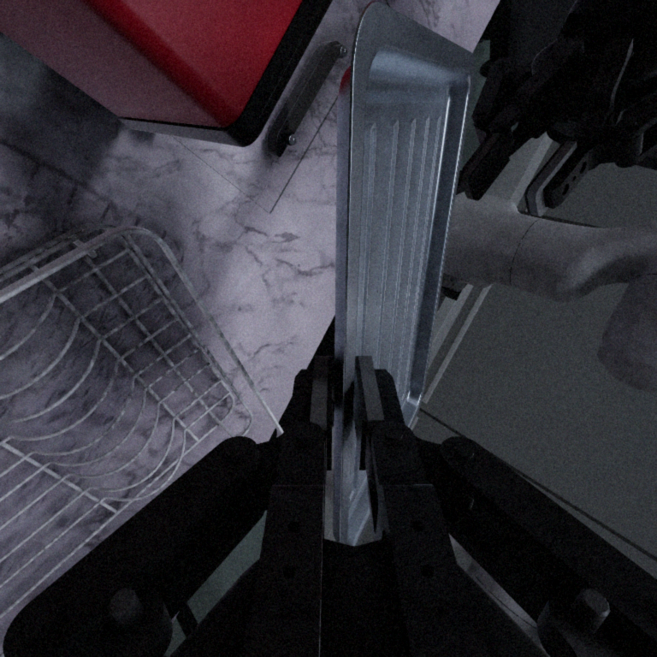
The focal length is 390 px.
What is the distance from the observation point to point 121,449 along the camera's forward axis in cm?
42.9

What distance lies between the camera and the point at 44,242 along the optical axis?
30.7 centimetres

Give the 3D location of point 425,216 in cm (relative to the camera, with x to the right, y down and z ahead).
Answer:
(5.3, -6.1, 21.2)

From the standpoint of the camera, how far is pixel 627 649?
0.239ft

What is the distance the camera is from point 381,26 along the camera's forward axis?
0.09 meters

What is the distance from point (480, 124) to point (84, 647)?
1.019 ft

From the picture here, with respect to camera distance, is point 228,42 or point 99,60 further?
point 99,60

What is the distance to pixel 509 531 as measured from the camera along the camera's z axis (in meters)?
0.09

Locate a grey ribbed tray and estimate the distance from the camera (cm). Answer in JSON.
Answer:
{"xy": [385, 81], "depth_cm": 12.4}

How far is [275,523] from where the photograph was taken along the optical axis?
0.08 metres

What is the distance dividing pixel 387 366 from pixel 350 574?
0.14 m

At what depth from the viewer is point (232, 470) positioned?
9.9 cm

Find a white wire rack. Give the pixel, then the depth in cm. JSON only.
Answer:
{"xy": [41, 275], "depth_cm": 23.2}

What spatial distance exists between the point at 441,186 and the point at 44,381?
0.37 m

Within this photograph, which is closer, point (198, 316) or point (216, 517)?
point (216, 517)

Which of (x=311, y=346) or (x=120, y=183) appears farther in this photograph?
(x=311, y=346)

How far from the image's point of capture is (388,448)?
105mm

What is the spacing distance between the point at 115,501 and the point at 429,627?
494mm

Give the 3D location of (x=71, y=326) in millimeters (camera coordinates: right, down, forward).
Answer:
(-229, -2, 345)
